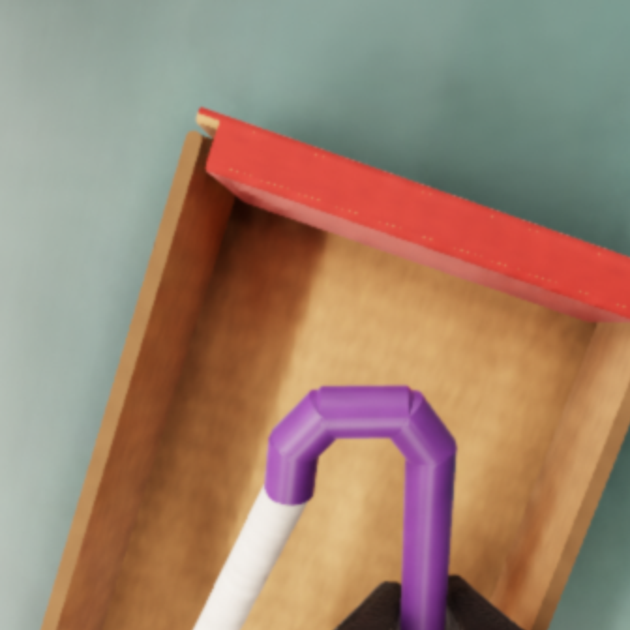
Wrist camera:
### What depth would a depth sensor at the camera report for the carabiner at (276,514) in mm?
110mm

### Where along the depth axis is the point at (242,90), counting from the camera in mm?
160mm

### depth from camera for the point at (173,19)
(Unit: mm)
161mm

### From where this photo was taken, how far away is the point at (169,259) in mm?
130mm

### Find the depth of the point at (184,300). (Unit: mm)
146mm

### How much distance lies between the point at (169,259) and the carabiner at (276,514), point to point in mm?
44mm

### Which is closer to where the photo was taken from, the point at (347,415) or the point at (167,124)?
the point at (347,415)

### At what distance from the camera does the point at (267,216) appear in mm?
157mm

